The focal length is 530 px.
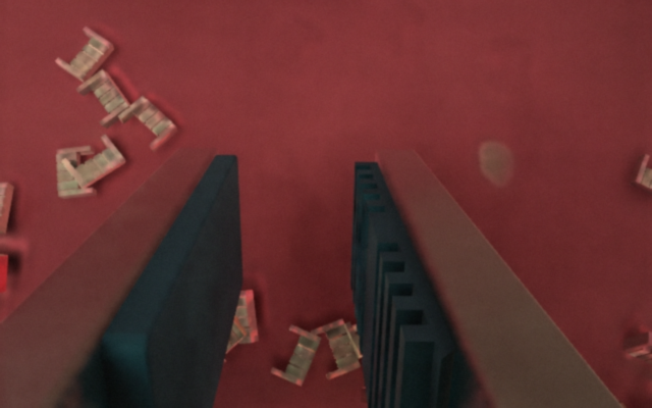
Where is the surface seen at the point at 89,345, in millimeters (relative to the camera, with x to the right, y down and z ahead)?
(-15, 9, 33)

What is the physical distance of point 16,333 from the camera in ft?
0.111

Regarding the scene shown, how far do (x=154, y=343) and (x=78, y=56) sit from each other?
112mm

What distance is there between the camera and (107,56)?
0.132 metres

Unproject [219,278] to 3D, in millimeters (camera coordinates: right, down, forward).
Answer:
(-12, 9, 63)

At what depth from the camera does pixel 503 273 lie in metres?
0.042

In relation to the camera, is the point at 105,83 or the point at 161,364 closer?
the point at 161,364

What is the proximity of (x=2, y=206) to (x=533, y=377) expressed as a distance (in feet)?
0.404

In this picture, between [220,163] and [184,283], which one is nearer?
[184,283]

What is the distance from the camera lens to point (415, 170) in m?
0.069

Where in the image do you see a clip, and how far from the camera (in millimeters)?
[644,179], 134 millimeters

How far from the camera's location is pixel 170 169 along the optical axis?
6.7 centimetres

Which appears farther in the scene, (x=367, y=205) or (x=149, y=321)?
(x=367, y=205)

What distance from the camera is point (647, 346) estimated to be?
0.122m

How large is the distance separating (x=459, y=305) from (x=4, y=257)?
112 mm

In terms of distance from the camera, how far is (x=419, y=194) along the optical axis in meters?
0.060

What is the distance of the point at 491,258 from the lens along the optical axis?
0.045 metres

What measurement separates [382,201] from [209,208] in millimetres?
20
